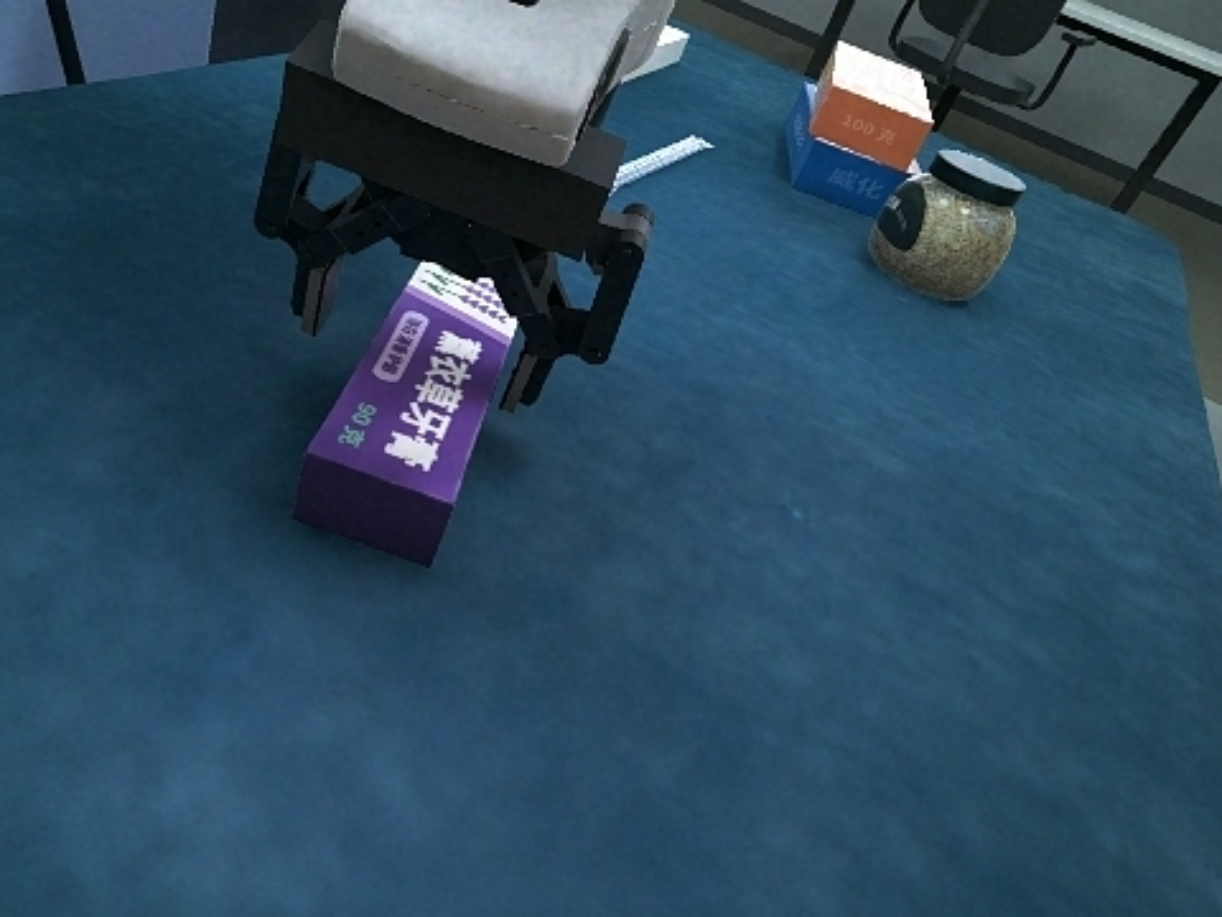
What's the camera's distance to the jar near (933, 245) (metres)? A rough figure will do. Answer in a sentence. The jar near (933, 245) sits 0.74 m from the camera.
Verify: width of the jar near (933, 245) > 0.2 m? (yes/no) No
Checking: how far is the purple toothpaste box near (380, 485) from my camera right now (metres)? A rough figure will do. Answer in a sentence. The camera sees the purple toothpaste box near (380, 485) at a depth of 0.35 m.
